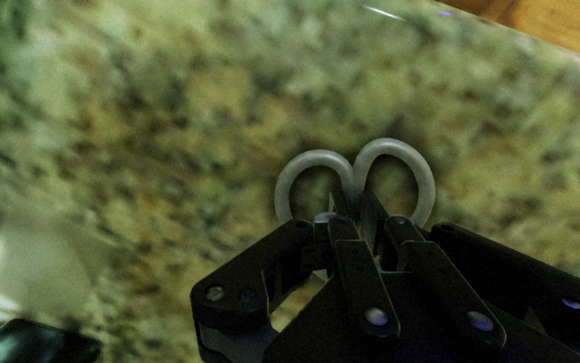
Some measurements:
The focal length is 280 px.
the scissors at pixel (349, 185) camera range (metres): 0.161
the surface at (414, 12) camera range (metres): 0.140
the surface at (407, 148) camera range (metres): 0.152
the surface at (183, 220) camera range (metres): 0.183
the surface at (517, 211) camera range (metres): 0.173
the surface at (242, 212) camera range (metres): 0.180
